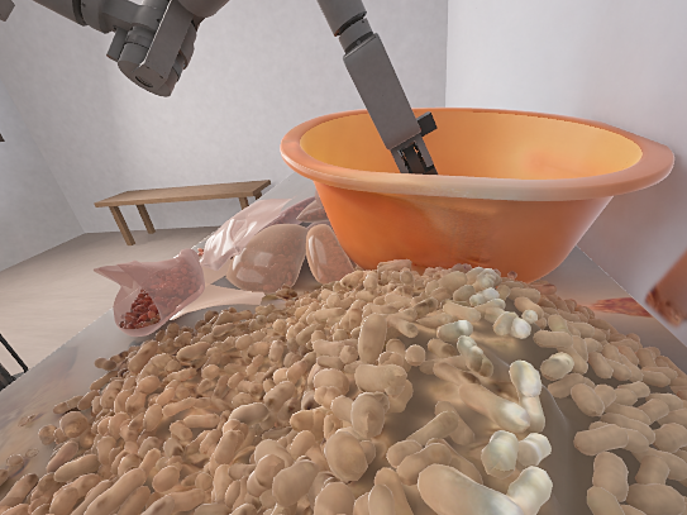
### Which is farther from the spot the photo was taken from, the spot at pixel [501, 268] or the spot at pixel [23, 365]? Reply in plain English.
The spot at pixel [23, 365], by depth.

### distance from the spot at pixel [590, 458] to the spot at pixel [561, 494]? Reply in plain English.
That's roughly 3.9cm.

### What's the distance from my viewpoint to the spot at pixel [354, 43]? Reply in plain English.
Roughly 41.3cm from the viewpoint.

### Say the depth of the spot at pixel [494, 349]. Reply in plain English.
Around 20.6cm.

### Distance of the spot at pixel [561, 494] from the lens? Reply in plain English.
It's 12.9cm away.

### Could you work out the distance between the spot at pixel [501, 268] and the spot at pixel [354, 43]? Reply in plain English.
The distance is about 33.0cm.

